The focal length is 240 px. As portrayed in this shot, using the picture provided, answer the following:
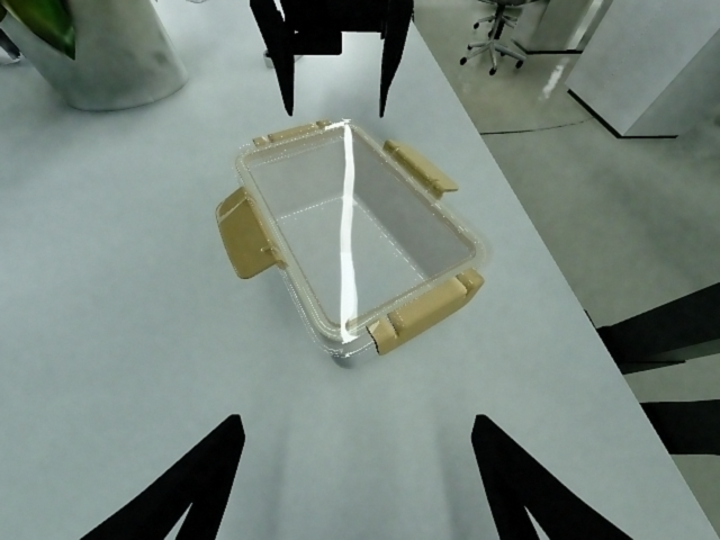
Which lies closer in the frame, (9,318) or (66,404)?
(66,404)

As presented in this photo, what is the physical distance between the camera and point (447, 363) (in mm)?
173

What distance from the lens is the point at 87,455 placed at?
0.474 feet

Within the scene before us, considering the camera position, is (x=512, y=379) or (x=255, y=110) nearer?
(x=512, y=379)

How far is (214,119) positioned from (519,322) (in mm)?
453

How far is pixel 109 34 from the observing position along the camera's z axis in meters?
0.315

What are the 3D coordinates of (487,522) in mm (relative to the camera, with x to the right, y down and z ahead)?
(68, 134, 130)

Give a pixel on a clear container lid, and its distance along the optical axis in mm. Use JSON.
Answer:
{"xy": [365, 215], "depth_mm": 146}

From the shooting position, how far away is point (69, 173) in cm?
28.6

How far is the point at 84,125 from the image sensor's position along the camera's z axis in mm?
344

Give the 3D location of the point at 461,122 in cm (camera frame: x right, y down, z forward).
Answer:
(14.8, -21.4, 35.4)

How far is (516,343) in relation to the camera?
18.1 cm

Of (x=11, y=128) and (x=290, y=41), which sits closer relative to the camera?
(x=290, y=41)

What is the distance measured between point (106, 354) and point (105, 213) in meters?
0.163

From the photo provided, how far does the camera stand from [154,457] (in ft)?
0.473

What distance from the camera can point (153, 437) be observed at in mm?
149

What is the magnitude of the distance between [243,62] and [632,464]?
72.0 cm

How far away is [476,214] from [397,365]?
6.93 inches
